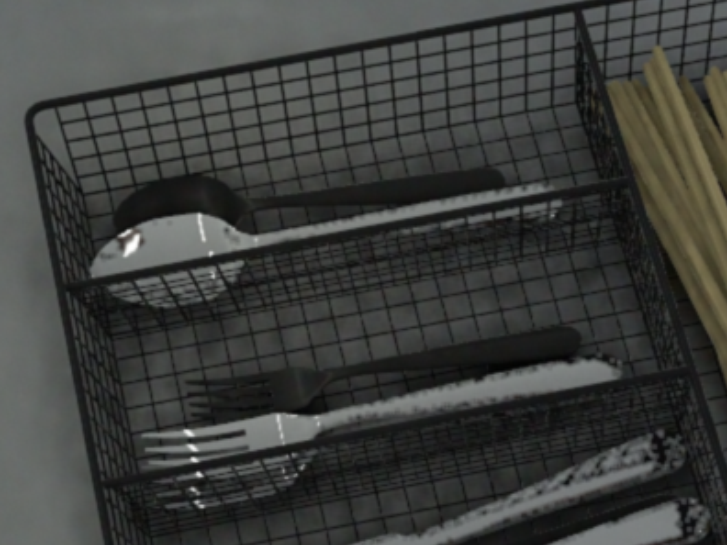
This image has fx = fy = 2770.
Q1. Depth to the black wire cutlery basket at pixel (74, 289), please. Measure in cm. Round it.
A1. 106

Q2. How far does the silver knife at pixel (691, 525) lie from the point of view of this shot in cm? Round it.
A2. 105

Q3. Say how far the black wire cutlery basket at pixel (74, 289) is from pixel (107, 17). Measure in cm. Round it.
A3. 17

